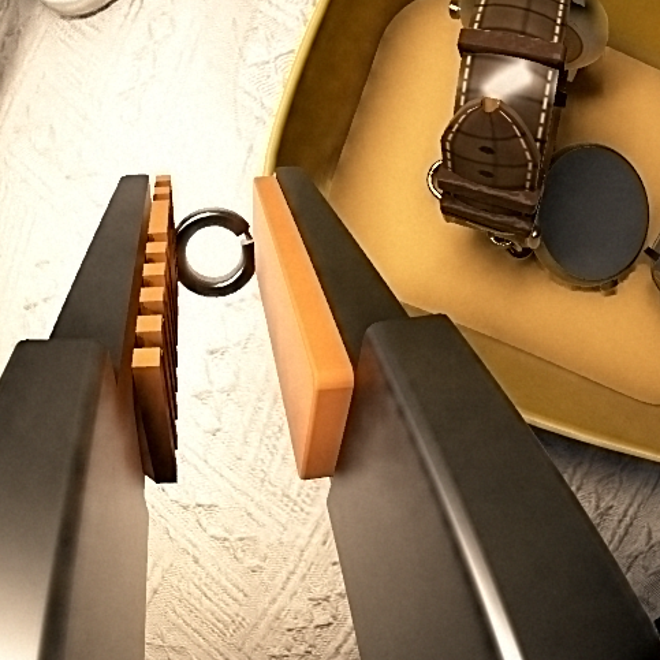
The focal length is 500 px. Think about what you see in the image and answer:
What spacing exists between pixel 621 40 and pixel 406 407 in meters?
0.154

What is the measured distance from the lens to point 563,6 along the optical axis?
0.078 metres

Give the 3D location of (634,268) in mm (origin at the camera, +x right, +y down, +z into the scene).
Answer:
(94, -12, 135)

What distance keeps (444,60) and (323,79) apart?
0.052 m

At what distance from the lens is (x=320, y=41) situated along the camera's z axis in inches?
3.72

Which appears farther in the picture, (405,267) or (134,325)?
(405,267)

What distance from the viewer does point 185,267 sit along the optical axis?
68 millimetres

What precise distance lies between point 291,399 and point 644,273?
13.4 cm

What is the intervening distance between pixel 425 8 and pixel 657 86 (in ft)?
0.266

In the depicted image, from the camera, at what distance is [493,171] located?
0.082 metres

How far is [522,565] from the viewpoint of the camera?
0.021 meters

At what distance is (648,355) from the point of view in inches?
5.40

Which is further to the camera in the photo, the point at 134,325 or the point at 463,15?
the point at 463,15

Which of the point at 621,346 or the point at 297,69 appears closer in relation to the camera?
the point at 297,69

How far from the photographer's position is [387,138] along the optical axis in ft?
0.449

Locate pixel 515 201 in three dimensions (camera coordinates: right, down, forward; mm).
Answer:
(35, -21, 86)

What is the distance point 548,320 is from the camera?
14.0 centimetres
